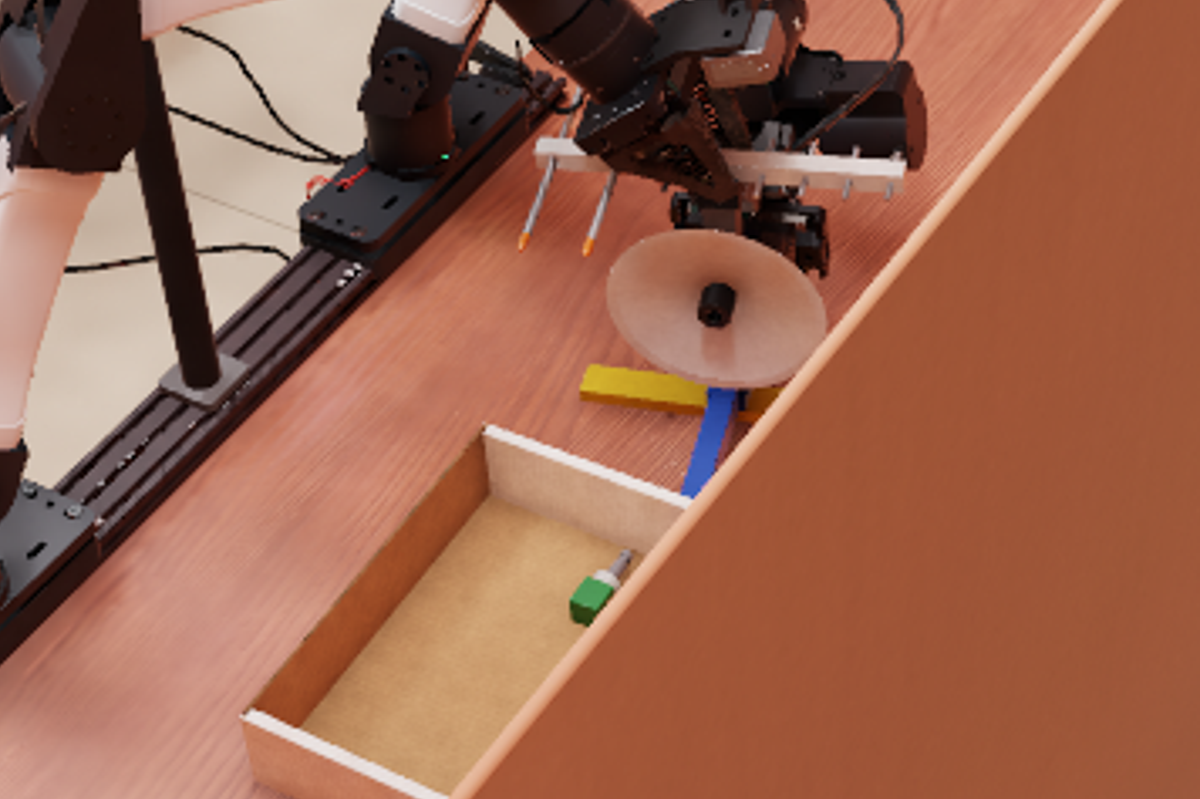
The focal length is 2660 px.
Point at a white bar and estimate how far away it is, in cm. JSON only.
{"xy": [790, 170], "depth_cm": 159.2}
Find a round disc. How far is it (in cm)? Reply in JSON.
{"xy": [709, 281], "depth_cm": 166.1}
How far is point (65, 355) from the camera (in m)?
2.998
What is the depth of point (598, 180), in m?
1.955
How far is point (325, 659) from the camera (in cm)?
158.9
